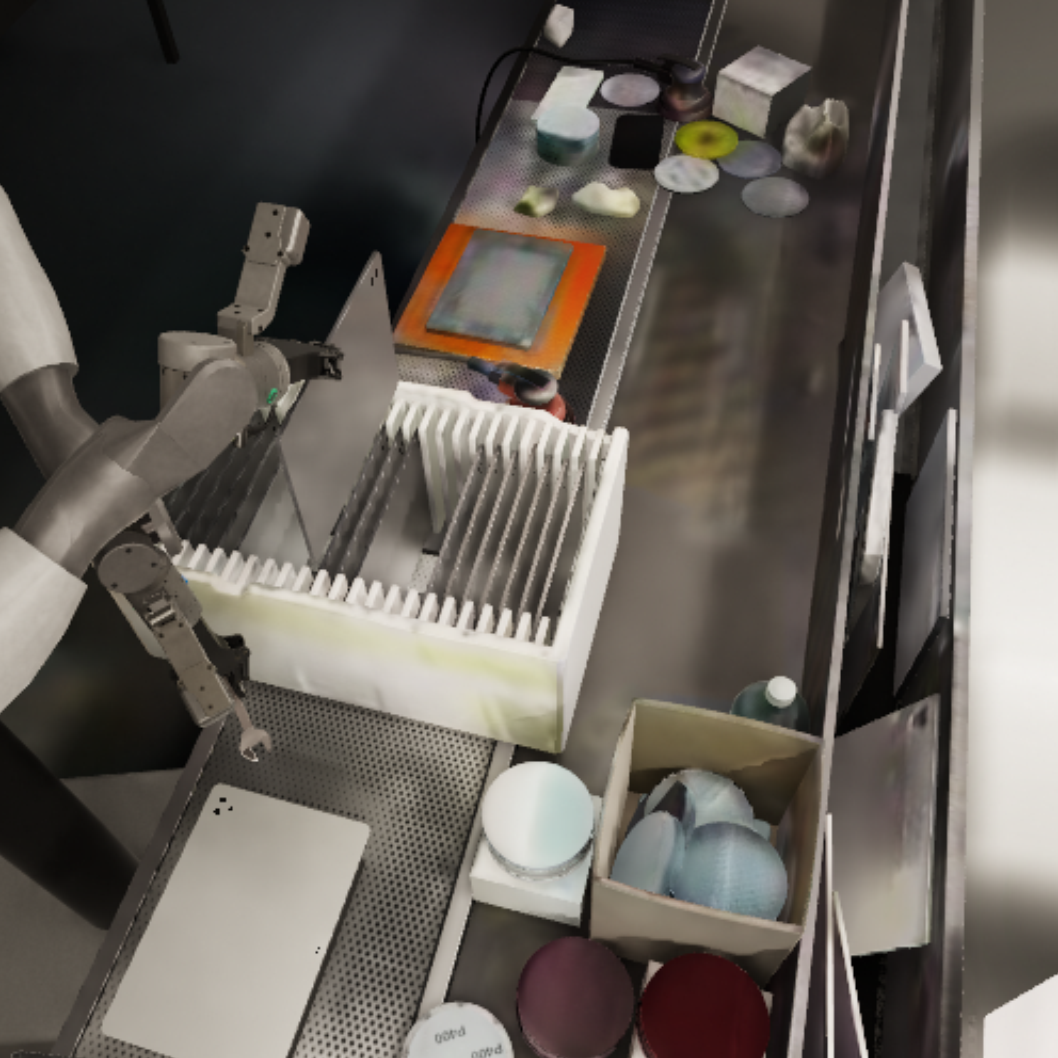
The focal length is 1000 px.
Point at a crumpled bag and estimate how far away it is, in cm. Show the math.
Location: (811, 131)
Endpoints: (785, 133), (846, 141)
Size in the image = sqrt((846 - 785)**2 + (141 - 133)**2) = 62 px
Physical size ~ 11.6 cm
Depth = focal length * physical size / size in the image = 1000 * 11.6 / 62 = 187.1 cm
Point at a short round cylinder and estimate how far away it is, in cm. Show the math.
Location: (574, 137)
Endpoints: (535, 136), (599, 136)
Size in the image = 599 - 535 = 64 px
Physical size ~ 12.4 cm
Depth = focal length * physical size / size in the image = 1000 * 12.4 / 64 = 193.8 cm
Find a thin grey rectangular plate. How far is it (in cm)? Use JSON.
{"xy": [346, 414], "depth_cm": 111.3}
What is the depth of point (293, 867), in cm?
113.8
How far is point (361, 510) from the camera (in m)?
1.301
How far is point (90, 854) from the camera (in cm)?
154.6
